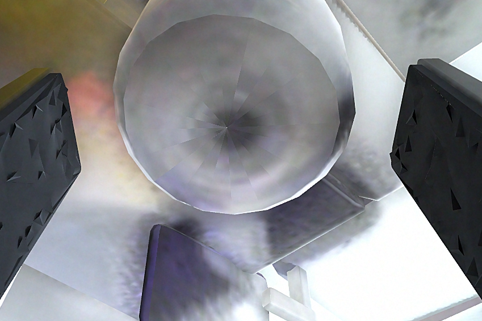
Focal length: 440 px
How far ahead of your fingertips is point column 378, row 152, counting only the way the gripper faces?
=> About 1.0 inches.
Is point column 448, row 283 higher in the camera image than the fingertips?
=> No.
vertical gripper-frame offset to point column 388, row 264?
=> 2.9 inches down in the wrist view.
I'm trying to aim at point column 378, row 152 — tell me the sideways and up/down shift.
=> Approximately 1.6 inches to the right and 0.7 inches down.
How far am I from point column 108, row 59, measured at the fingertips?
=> The gap is 1.4 inches.
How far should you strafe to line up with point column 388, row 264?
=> 2.3 inches to the right, approximately.
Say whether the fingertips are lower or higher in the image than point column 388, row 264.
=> The fingertips are higher in the image.
